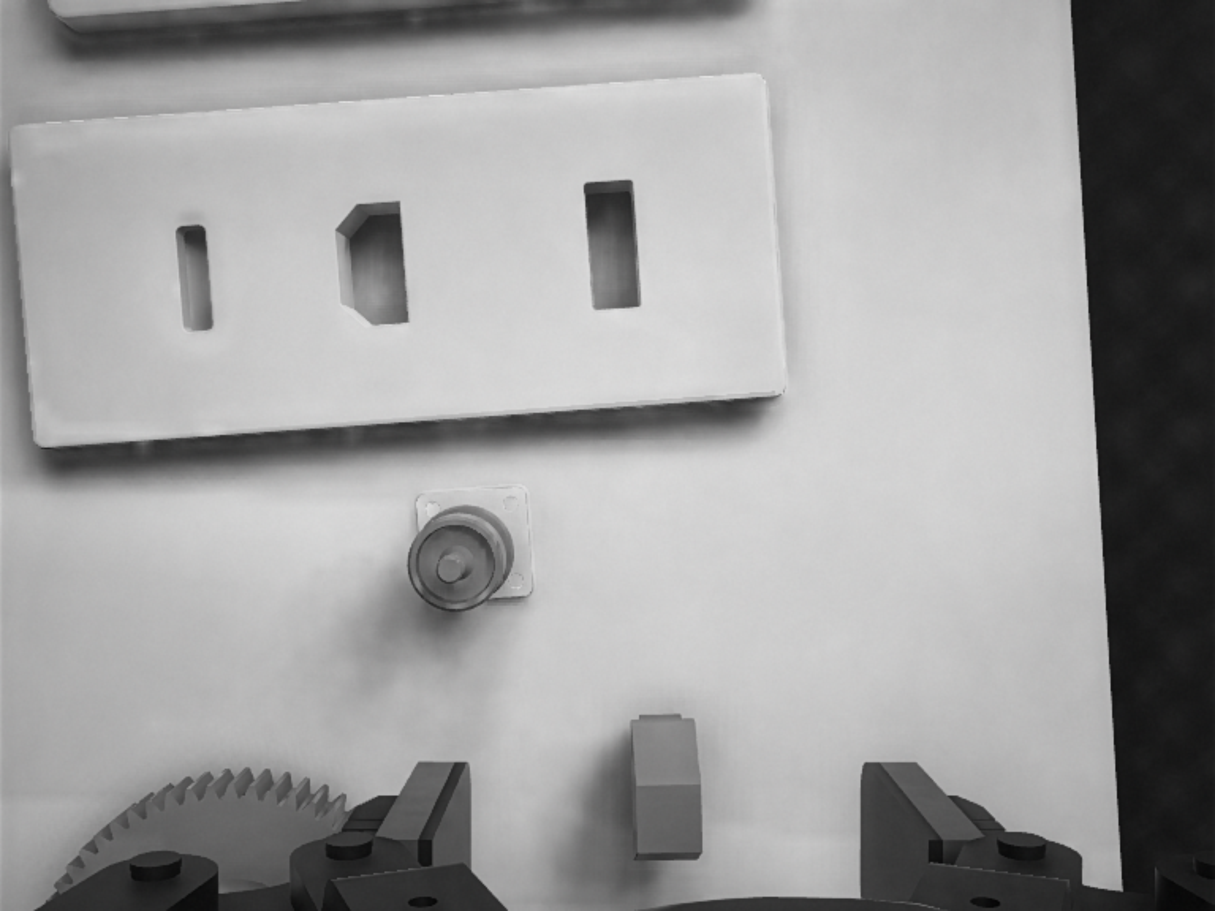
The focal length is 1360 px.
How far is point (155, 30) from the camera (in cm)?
21.4
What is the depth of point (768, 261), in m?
0.21
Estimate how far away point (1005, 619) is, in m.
0.22
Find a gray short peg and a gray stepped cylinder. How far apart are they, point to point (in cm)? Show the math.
Gray short peg: at (668, 812), depth ≈ 19.3 cm
Gray stepped cylinder: at (475, 538), depth ≈ 19.3 cm
Offset in the image plane ≈ 4.8 cm
Depth offset = 19.3 - 19.3 = 0.0 cm
Distance = √(offset in the image plane² + depth offset²) = √(4.8² + 0.0²) = 4.8 cm
